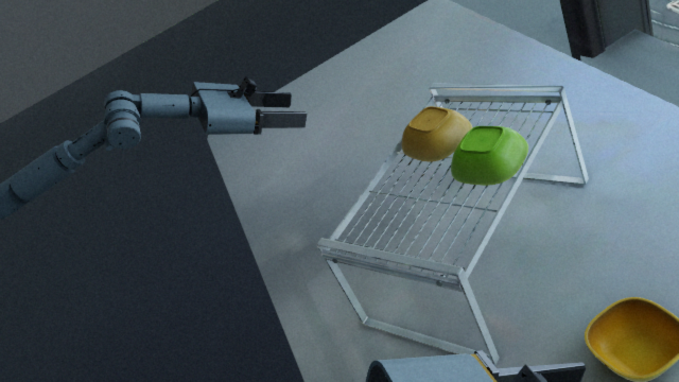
Query: Depth reading at the yellow bowl near (644, 350)?
Result: 700 millimetres
Query: Work out how far the wire shelf near (367, 263) is from the camera's viewpoint.
Result: 765 millimetres
Query: please estimate depth for pixel (334, 126)
Result: 1347 millimetres
